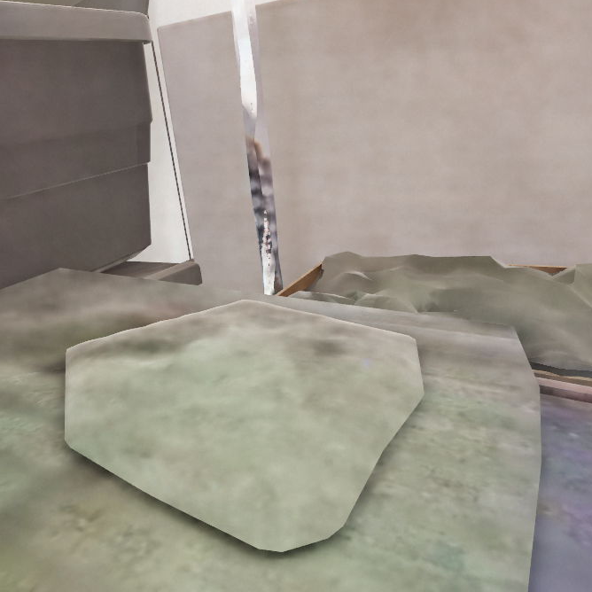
**Question:** Estimate the camera's range to point (112, 140).
**Answer:** About 61.0 centimeters.

**Question:** Along the viewing direction, how far away is point (516, 423)?
**Answer:** About 23.0 centimeters.

**Question:** depth of point (542, 510)
**Answer:** About 18.2 centimeters.

**Question:** How much distance separates the camera from point (344, 91)?
**Answer:** About 53.8 centimeters.

**Question:** Depth of point (180, 146) minus depth of point (460, 53)?
**Answer:** About 18.4 centimeters.

